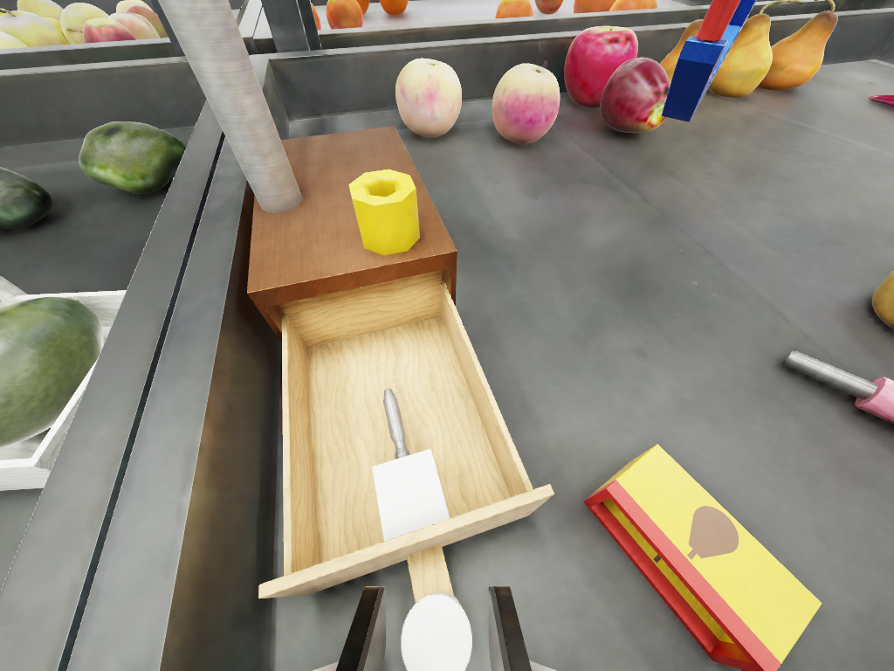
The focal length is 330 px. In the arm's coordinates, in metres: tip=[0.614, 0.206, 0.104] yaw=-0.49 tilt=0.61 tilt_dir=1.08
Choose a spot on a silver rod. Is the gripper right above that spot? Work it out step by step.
Silver rod: at (392, 417)
Where the gripper would land: (439, 607)
Offset right in the picture ≈ -0.025 m
Offset up in the picture ≈ 0.077 m
Picture right, in the arm's axes = (cos(yaw), sin(yaw)) = (cos(-0.49), sin(-0.49)) = (0.882, -0.471)
Picture up, in the arm's axes = (-sin(yaw), cos(yaw)) = (0.471, 0.882)
Move = offset right * picture right + offset up * picture up = -0.025 * (0.882, -0.471) + 0.077 * (0.471, 0.882) = (0.014, 0.080) m
Target = tip + move = (0.614, 0.206) + (0.014, 0.080) = (0.628, 0.286) m
Length of the move = sqrt(0.014^2 + 0.080^2) = 0.081 m
Lined up (within 0.02 m)? 0.081 >= 0.02, so no
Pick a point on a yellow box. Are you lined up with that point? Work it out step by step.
Yellow box: at (655, 515)
Where the gripper would land: (439, 607)
Offset right in the picture ≈ 0.095 m
Offset up in the picture ≈ 0.032 m
Picture right, in the arm's axes = (cos(yaw), sin(yaw)) = (cos(-0.49), sin(-0.49)) = (0.882, -0.471)
Picture up, in the arm's axes = (-sin(yaw), cos(yaw)) = (0.471, 0.882)
Move = offset right * picture right + offset up * picture up = 0.095 * (0.882, -0.471) + 0.032 * (0.471, 0.882) = (0.099, -0.017) m
Target = tip + move = (0.614, 0.206) + (0.099, -0.017) = (0.713, 0.189) m
Length of the move = sqrt(0.099^2 + (-0.017)^2) = 0.100 m
Lined up (within 0.02 m)? 0.100 >= 0.02, so no
